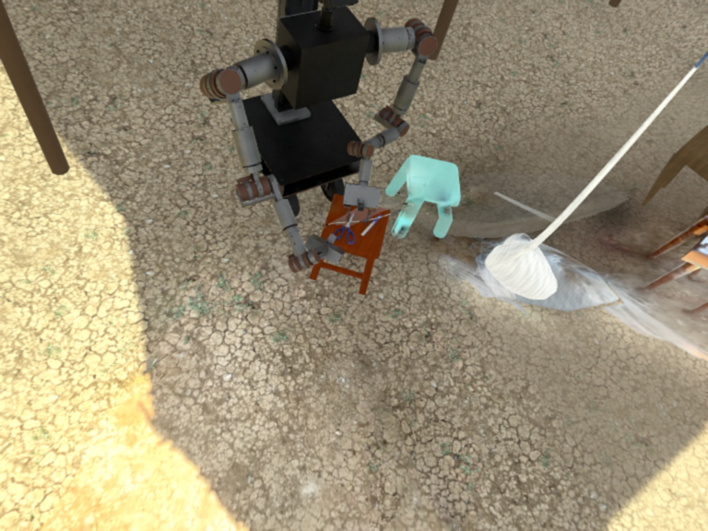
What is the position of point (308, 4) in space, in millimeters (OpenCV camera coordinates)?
(-177, -1013, 2048)

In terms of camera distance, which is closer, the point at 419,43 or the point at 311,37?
the point at 311,37

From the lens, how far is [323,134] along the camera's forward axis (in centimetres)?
243.3

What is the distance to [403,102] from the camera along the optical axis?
224.4cm

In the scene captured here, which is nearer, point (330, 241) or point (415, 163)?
point (330, 241)

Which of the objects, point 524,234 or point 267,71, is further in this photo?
point 524,234

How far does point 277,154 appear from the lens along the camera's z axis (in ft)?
7.61

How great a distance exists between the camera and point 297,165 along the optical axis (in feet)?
7.57

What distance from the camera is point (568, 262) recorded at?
8.843 feet

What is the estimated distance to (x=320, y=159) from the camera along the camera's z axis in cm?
235.1

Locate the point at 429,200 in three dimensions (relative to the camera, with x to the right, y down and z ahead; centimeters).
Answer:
(35.1, -30.4, 246.9)

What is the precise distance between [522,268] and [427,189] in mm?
573

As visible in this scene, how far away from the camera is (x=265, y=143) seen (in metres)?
2.34

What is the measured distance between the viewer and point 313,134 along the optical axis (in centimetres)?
242.3

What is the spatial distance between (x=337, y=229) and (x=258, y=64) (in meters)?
0.73

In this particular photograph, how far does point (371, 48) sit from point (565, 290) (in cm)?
149.9

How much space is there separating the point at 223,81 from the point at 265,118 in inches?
27.31

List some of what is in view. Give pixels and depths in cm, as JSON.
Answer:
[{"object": "reddish-orange stool", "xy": [368, 242], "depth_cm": 222.8}, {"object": "teal plastic seat", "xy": [444, 188], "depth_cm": 247.2}, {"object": "wooden furniture", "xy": [695, 261], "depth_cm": 246.8}]
